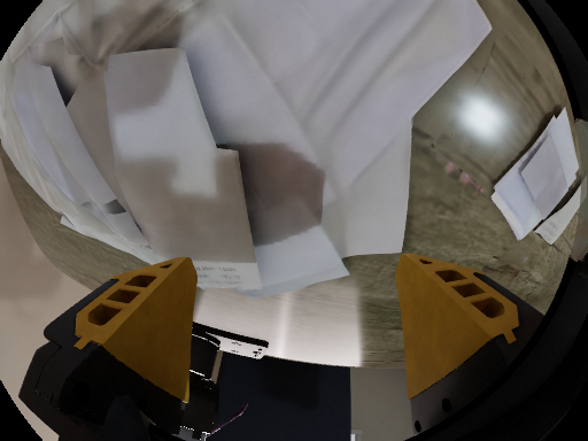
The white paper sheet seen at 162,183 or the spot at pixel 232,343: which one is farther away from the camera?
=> Of the pair the white paper sheet seen at 162,183 and the spot at pixel 232,343, the one farther out is the spot at pixel 232,343.
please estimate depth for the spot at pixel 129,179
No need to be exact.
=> Judging by eye, the spot at pixel 129,179 is 10 cm from the camera.
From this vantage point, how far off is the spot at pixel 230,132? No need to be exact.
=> The distance from the camera to the spot at pixel 230,132 is 9 cm.
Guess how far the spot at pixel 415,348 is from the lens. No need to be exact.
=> Measured from the camera, the spot at pixel 415,348 is 7 cm away.
